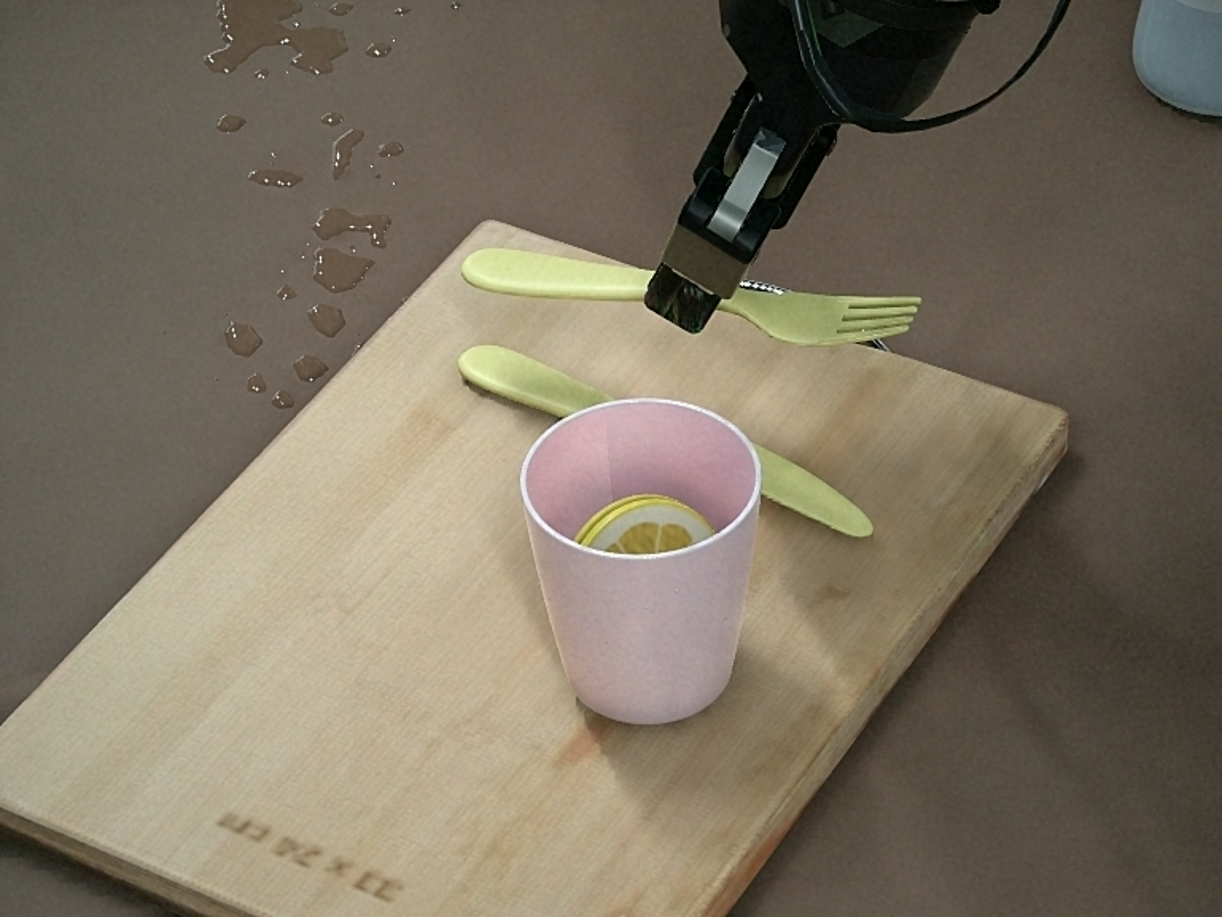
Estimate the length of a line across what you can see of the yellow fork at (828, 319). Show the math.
True size ≈ 6.0 cm
Edges: (733, 314), (905, 324)
Size in pixels = √((905 - 733)² + (324 - 314)²) = 172 px
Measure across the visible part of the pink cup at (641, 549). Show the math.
True size ≈ 10.4 cm
Edges: (641, 398), (641, 724)
Size in pixels = 724 - 398 = 326 px
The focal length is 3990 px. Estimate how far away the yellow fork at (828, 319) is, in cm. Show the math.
Distance from the camera = focal length · true size / size in pixels = 3990 · 6.0 / 172 = 139.2 cm
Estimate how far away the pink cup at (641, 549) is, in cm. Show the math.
Distance from the camera = focal length · true size / size in pixels = 3990 · 10.4 / 326 = 127.3 cm
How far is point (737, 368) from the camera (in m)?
1.416
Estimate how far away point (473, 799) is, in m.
1.262
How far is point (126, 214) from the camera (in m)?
1.524
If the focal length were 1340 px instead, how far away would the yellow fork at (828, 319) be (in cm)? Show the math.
Distance from the camera = focal length · true size / size in pixels = 1340 · 6.0 / 172 = 46.7 cm
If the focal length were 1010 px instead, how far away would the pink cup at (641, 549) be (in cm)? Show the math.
Distance from the camera = focal length · true size / size in pixels = 1010 · 10.4 / 326 = 32.2 cm
